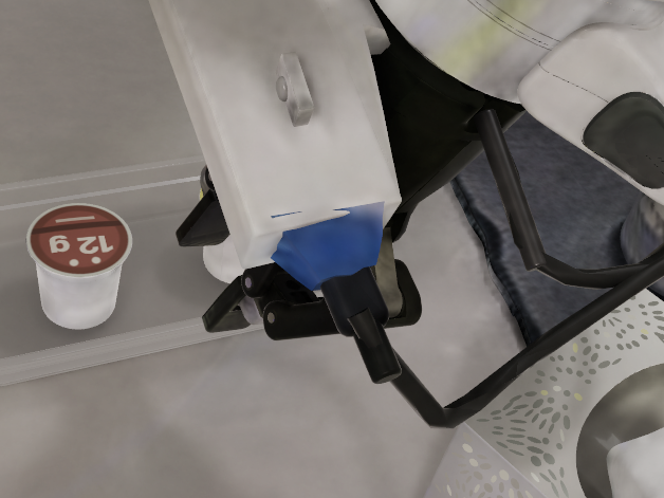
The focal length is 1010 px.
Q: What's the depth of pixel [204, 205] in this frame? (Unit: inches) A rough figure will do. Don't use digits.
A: Sixteen inches.
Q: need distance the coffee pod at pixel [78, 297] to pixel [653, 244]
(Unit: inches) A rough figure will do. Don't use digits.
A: Twelve inches.
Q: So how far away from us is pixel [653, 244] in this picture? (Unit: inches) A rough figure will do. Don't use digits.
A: Twenty-two inches.
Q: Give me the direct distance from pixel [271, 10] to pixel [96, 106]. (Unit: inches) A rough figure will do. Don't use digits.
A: Fifteen inches.
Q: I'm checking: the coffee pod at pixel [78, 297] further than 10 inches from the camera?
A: Yes.
